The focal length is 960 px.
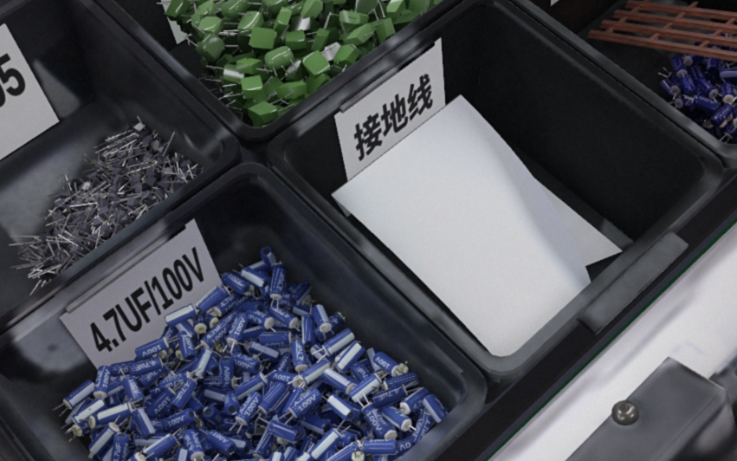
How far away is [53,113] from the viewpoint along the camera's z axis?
423mm

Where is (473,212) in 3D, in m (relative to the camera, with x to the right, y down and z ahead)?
(0.038, -0.006, 0.348)

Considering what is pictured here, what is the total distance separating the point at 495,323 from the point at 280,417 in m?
0.08

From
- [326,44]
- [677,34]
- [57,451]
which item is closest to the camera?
[57,451]

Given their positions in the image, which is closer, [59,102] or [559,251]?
[559,251]

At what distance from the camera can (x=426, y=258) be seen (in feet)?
1.12

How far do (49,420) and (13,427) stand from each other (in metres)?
0.04

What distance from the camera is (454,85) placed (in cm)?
40.0

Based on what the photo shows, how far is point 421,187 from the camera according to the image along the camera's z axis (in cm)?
35.4

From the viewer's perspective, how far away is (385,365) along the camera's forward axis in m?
0.33

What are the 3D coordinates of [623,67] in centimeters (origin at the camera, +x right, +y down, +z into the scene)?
(11.7, -7.5, 43.8)

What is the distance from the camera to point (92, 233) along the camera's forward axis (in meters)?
0.37

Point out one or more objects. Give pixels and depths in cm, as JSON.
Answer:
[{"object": "white paper sheet", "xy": [437, 216], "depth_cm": 34.9}]

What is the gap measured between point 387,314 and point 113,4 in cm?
17.0

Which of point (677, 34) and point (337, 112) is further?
point (677, 34)

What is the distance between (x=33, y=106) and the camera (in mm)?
413

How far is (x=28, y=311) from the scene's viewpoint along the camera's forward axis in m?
0.32

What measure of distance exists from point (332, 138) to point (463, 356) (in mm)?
106
